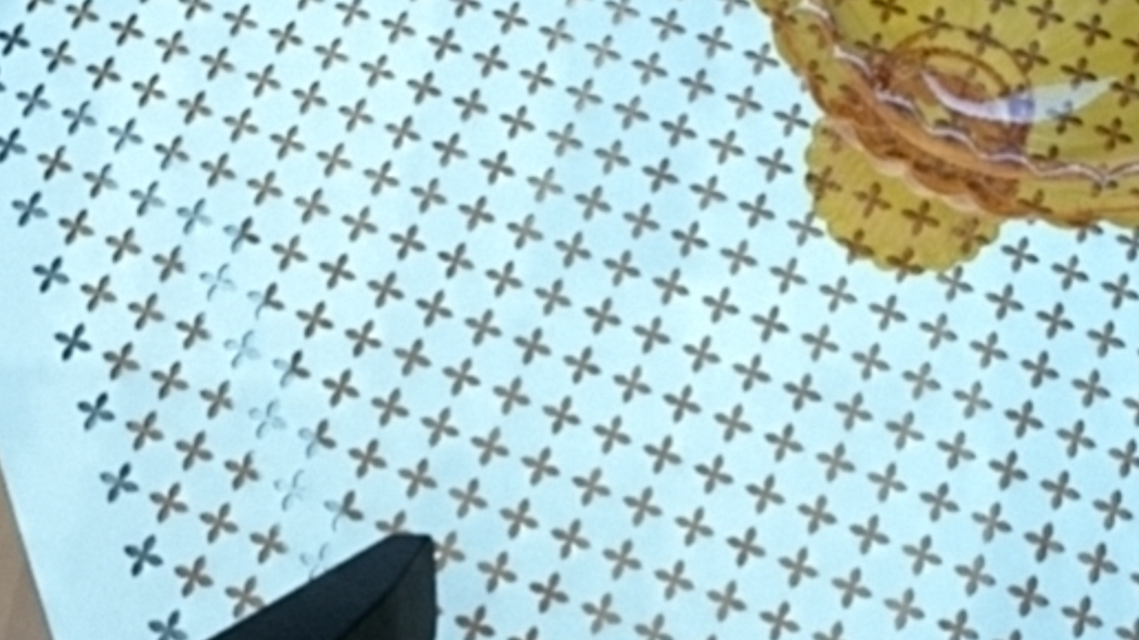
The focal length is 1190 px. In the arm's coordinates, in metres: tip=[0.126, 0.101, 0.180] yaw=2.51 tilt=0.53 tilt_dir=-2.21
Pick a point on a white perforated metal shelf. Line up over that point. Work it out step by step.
White perforated metal shelf: pixel (82, 521)
Spot straight below the gripper: (749, 586)
Gap right in the picture ≈ -0.110 m
Gap up in the picture ≈ 0.009 m
Picture right, in the arm's axes = (cos(yaw), sin(yaw)) = (cos(2.51), sin(2.51)) = (-0.807, 0.590)
Picture up, in the arm's axes = (-sin(yaw), cos(yaw)) = (-0.590, -0.807)
Move = gap right * picture right + gap up * picture up = -0.110 * (-0.807, 0.590) + 0.009 * (-0.590, -0.807) = (0.083, -0.072) m
New position = tip + move = (0.126, 0.101) + (0.083, -0.072) = (0.209, 0.029) m
Distance to move = sqrt(0.083^2 + (-0.072)^2) = 0.110 m
Lined up already (within 0.02 m)? 0.110 >= 0.02, so no
